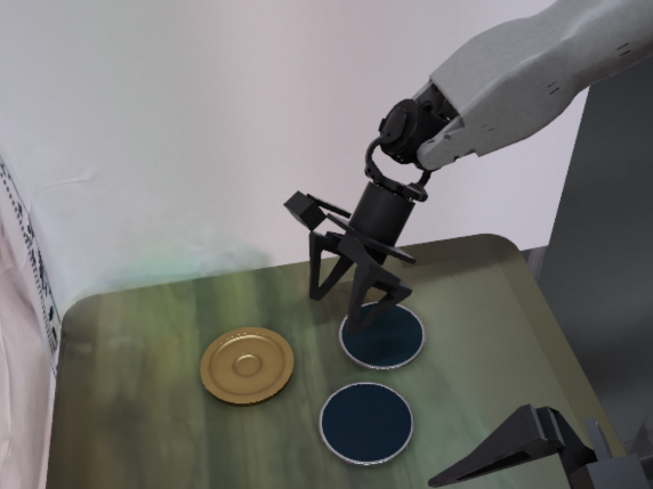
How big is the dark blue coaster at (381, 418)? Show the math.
Physical span ≈ 10.5 cm
Edges: (318, 424), (414, 424)
Apparent span = 414 − 318 = 96 px
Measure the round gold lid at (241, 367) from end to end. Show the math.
Physical span ≈ 11.0 cm
Edges: (199, 367), (293, 367)
Apparent span = 293 − 199 = 94 px
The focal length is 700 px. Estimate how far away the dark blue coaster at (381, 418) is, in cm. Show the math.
Distance from the camera = focal length × physical span ÷ apparent span = 700 × 10.5 ÷ 96 = 76.6 cm
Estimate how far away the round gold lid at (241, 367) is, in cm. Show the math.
Distance from the camera = focal length × physical span ÷ apparent span = 700 × 11.0 ÷ 94 = 81.9 cm
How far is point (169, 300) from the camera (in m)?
0.92
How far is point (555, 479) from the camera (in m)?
0.73
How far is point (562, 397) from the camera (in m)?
0.80
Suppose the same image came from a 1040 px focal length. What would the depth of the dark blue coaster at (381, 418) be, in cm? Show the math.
Distance from the camera = focal length × physical span ÷ apparent span = 1040 × 10.5 ÷ 96 = 113.8 cm
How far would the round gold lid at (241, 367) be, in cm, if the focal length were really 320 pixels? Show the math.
Distance from the camera = focal length × physical span ÷ apparent span = 320 × 11.0 ÷ 94 = 37.4 cm
